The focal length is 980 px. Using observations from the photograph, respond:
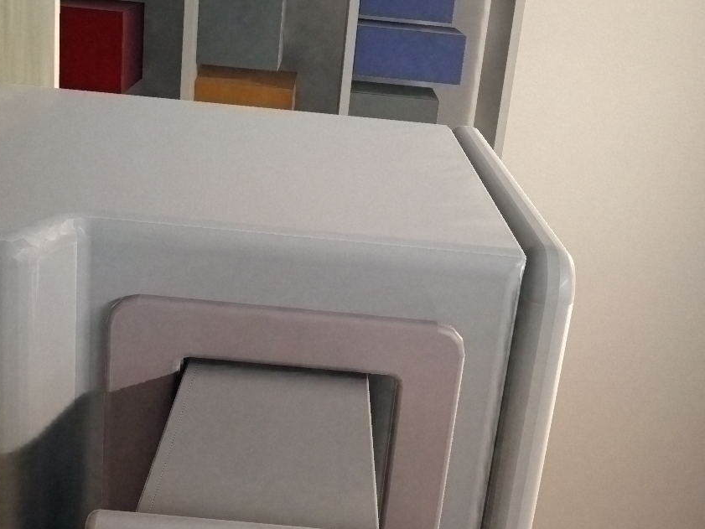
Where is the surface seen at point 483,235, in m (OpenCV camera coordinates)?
(0.026, -0.006, 0.197)

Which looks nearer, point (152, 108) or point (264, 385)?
point (264, 385)

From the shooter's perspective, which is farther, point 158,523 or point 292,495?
point 292,495

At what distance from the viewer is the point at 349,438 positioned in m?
0.169

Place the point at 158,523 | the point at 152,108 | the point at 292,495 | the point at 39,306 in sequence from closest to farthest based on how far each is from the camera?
the point at 158,523 < the point at 292,495 < the point at 39,306 < the point at 152,108

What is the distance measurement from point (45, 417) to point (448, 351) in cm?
7.7

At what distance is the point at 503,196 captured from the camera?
0.228 metres

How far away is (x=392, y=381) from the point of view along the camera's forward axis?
19.5 centimetres

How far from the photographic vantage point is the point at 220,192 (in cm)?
20.7

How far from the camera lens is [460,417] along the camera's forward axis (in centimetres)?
19.6

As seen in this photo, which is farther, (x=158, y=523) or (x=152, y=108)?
(x=152, y=108)

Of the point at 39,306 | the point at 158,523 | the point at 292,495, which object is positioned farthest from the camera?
the point at 39,306

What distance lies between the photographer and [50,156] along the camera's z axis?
22.3cm

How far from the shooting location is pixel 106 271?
7.30 inches

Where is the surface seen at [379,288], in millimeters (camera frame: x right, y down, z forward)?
(5, 5, 187)

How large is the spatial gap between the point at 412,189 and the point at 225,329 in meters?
0.064

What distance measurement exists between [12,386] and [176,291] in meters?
0.034

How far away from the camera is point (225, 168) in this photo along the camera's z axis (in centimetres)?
22.9

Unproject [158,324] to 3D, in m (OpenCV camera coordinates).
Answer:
(-0.037, 0.011, 0.186)

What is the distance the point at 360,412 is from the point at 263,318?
0.025 meters

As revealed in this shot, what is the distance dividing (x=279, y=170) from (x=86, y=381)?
0.069 m

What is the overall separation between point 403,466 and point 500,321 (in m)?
0.035

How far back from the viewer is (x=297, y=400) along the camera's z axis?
0.181 meters
